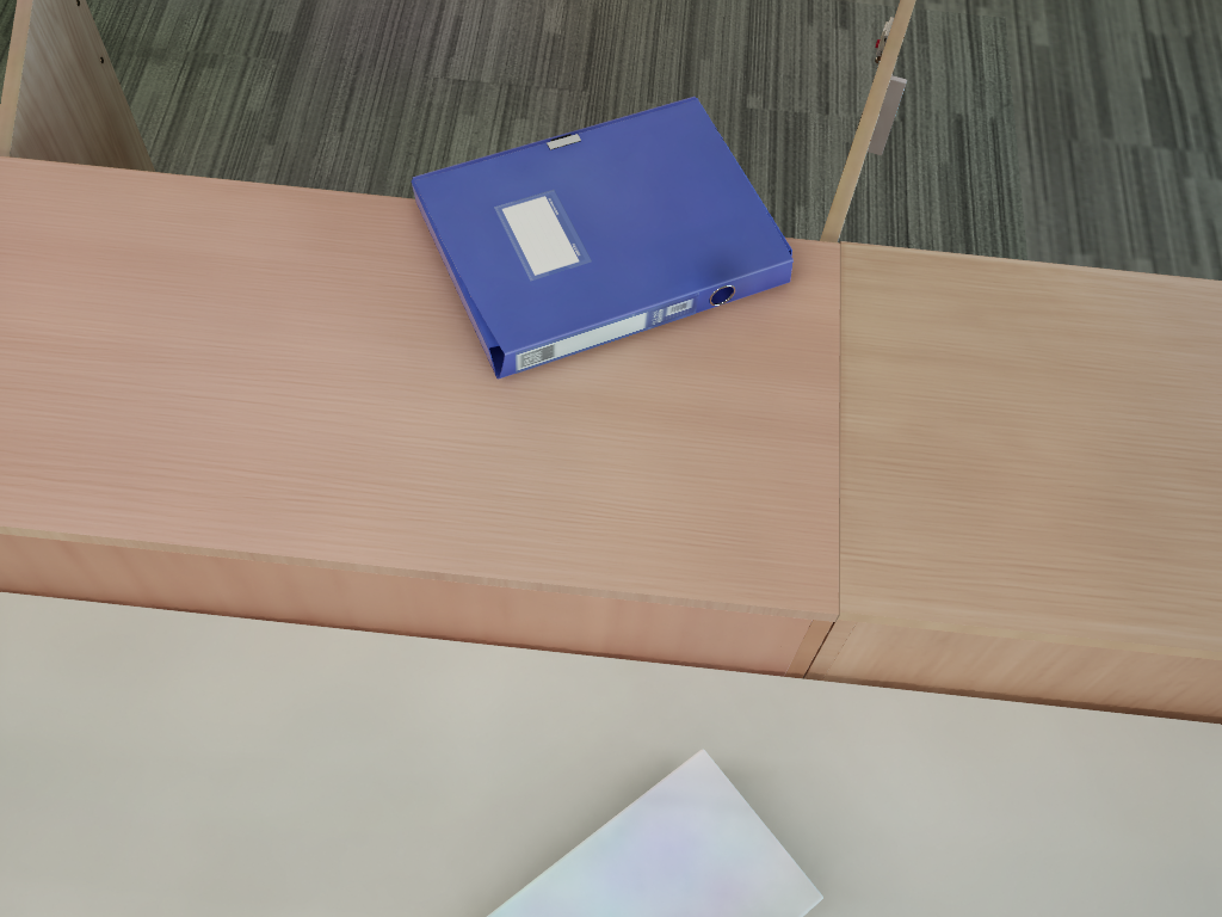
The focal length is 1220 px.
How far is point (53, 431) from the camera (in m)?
1.110
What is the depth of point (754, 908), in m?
0.992
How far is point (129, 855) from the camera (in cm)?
107.7
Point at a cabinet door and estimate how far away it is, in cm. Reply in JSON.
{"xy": [887, 97], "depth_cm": 157.3}
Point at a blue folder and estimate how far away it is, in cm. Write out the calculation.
Location: (538, 235)
Edges: (451, 279), (749, 180)
Size in the image = √((749 − 451)² + (279 − 180)²) = 314 px
Real size ≈ 32.2 cm
Depth = focal length × real size / size in the image = 1220 × 32.2 / 314 = 125.1 cm
